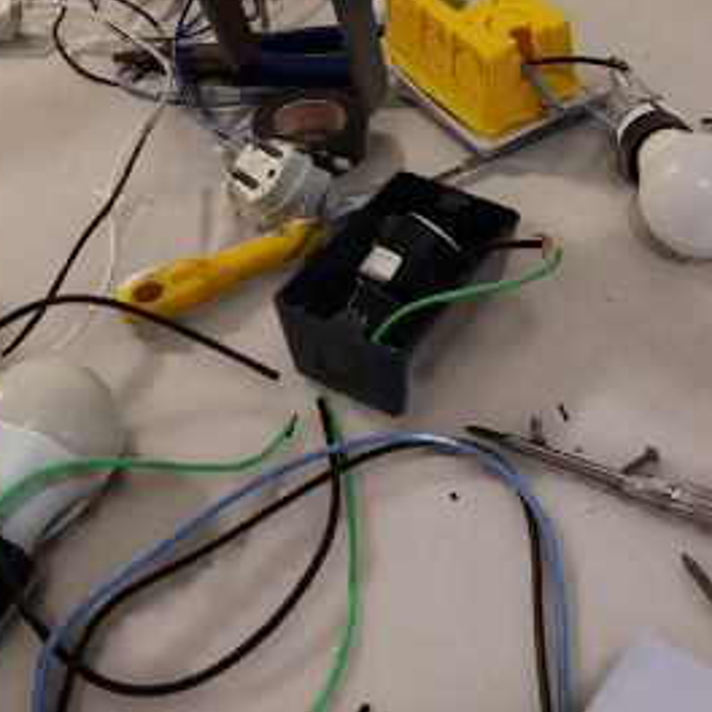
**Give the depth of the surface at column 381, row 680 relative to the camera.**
39 cm

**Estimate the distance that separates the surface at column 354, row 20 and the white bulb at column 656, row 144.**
17 cm

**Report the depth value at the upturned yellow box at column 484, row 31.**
56 cm

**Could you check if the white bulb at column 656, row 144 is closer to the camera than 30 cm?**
No

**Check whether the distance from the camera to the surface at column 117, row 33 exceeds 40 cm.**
Yes

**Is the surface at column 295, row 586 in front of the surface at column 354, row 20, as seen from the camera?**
Yes

